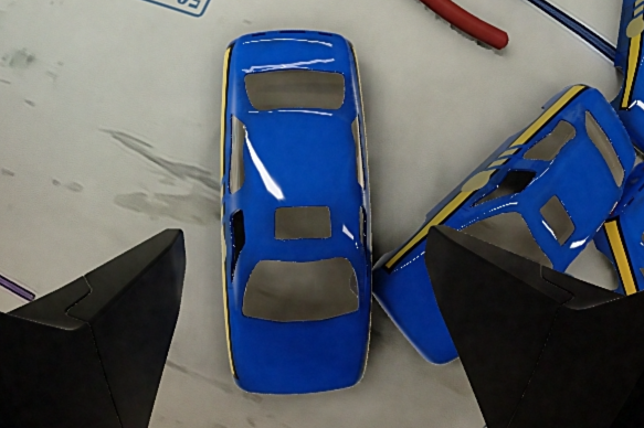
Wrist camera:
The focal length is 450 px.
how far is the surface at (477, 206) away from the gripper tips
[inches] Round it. 3 in
